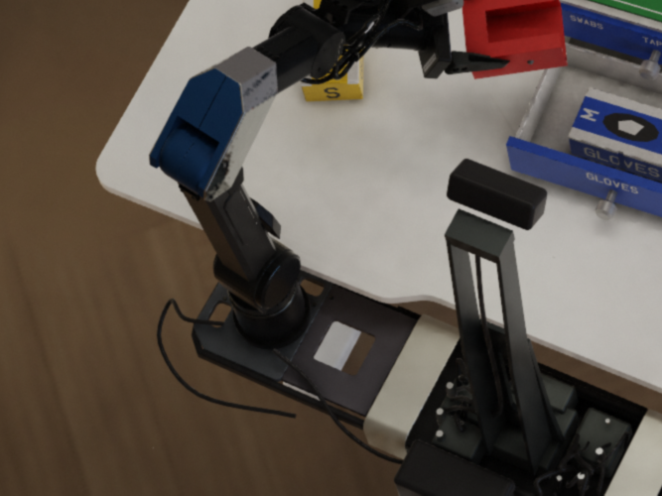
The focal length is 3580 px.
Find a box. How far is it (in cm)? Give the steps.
Pixel: (651, 136)
Edge pixels: (621, 168), (641, 104)
Apparent size = √((641 - 621)² + (168 - 104)²) = 67 px
Actual size ≈ 7.7 cm
Depth = focal length · actual size / apparent size = 3580 · 7.7 / 67 = 411.4 cm
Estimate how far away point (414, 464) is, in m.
4.028
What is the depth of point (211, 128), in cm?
372.9
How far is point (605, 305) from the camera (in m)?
4.031
